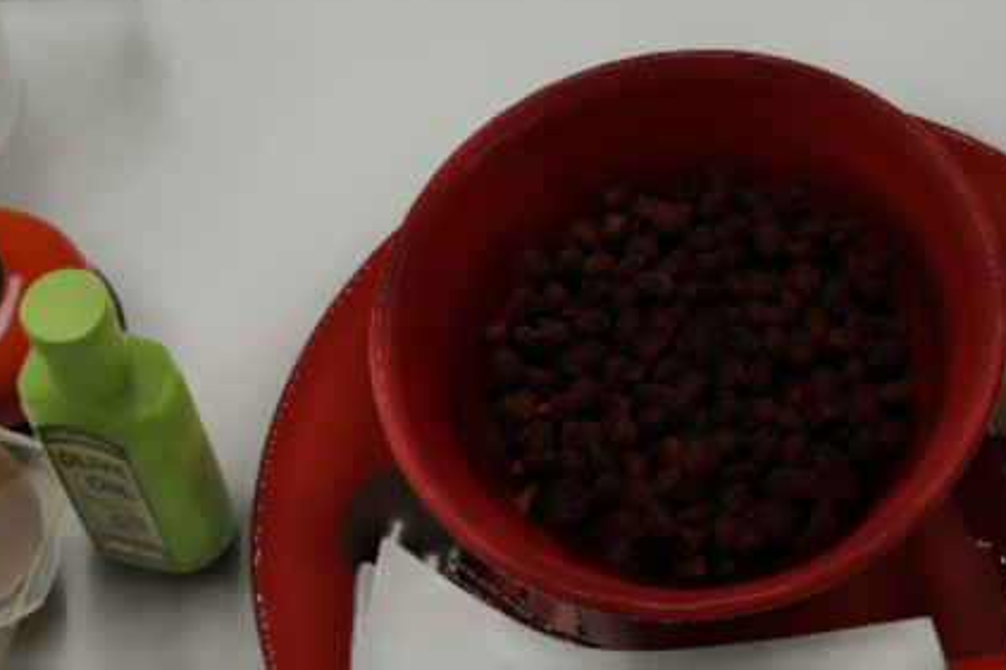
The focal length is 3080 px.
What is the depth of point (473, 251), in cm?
82.0
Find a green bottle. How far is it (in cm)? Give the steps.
Location: (125, 470)
Edges: (47, 458), (187, 388)
Apparent span = √((187 − 47)² + (458 − 388)²) = 157 px
Physical span ≈ 4.1 cm
Depth = focal length × physical span ÷ apparent span = 3080 × 4.1 ÷ 157 = 80.4 cm
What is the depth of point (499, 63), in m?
0.902
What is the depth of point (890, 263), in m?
0.817
